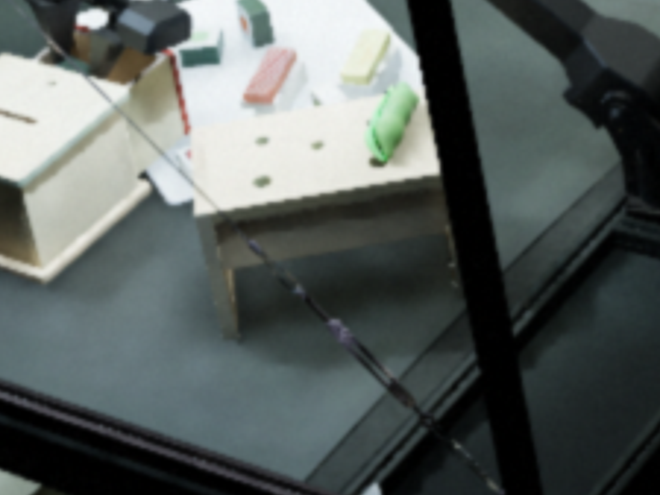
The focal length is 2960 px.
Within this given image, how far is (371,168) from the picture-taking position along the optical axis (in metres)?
2.341

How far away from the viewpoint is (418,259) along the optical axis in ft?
8.035

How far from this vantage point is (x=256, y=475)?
7.324 ft

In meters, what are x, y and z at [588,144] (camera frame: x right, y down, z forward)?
(0.222, -0.088, 2.545)

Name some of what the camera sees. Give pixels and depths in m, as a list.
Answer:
- wooden box (10, 183): 2.448 m

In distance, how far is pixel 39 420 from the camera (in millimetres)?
2346

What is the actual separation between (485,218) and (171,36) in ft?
2.141

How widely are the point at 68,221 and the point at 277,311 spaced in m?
0.217

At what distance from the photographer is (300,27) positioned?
2767 mm

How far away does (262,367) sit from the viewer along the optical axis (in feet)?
7.754

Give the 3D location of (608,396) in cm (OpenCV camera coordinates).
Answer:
(21.2, 11.4, 226.7)

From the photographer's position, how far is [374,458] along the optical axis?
2252 millimetres

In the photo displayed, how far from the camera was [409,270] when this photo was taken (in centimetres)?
243.8

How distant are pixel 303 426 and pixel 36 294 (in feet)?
1.043

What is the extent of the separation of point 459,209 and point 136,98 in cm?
70.0
